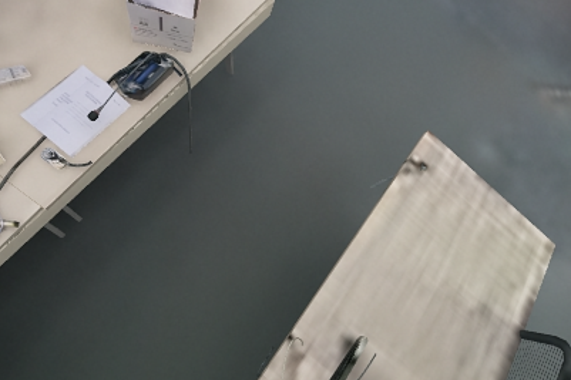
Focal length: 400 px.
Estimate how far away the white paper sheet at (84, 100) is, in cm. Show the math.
Physical span ≈ 28.3 cm
Edge pixels: (45, 135), (106, 82)
Apparent span = √((106 − 45)² + (135 − 82)²) = 81 px
Depth = focal length × physical span ÷ apparent span = 400 × 28.3 ÷ 81 = 139.8 cm
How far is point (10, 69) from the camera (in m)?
1.379
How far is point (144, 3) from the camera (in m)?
1.365
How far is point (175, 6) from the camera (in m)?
1.409
